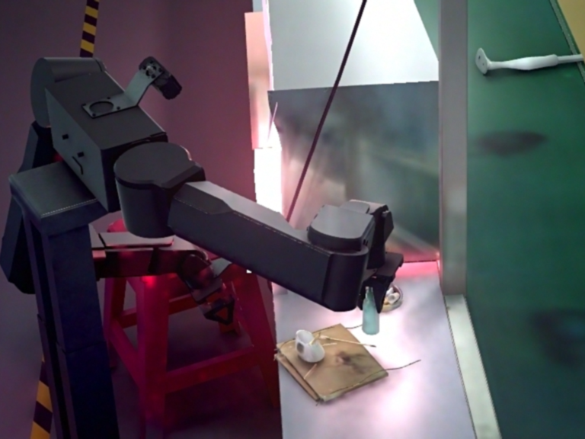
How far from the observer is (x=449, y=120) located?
9.108 ft

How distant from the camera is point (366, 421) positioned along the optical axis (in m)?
2.683

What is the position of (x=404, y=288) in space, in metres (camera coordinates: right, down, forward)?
(0.202, 0.124, 2.997)

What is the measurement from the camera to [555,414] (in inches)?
105.42

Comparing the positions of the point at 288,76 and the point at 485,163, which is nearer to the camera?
the point at 288,76

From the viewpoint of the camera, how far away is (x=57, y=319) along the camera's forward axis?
2.824 meters

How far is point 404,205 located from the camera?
300.6cm

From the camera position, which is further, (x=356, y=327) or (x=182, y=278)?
(x=182, y=278)

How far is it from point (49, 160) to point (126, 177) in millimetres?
430

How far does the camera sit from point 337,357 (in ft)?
9.225

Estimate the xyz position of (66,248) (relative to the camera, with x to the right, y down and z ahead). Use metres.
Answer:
(-0.369, 0.048, 2.744)

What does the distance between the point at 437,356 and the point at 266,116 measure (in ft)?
3.030

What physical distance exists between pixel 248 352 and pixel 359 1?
1.133 metres

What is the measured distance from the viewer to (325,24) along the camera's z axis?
3092 mm

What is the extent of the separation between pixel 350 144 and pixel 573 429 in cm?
64.9

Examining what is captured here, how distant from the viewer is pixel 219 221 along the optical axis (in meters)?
2.463

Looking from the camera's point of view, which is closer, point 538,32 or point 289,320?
point 289,320
